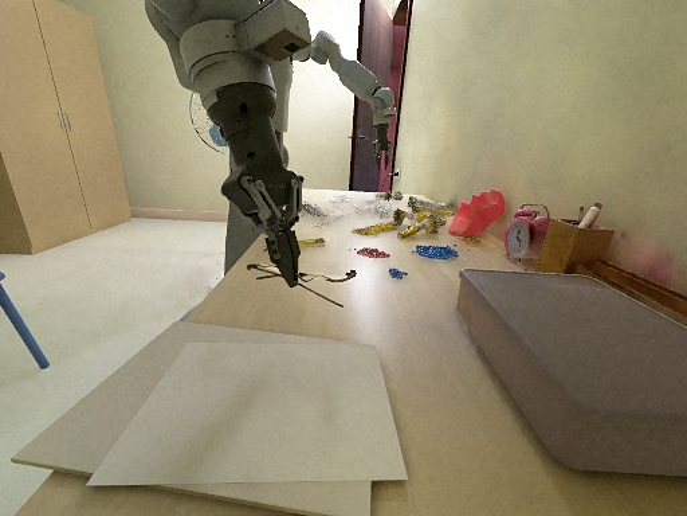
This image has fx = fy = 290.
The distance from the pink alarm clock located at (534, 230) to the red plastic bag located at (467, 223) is 8 inches.
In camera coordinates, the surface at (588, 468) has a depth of 8 inches.
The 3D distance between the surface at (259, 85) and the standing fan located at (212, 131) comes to 65 inches.
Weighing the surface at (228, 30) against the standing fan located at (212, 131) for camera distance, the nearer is the surface at (228, 30).
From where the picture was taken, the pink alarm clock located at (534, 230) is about 22 inches away.
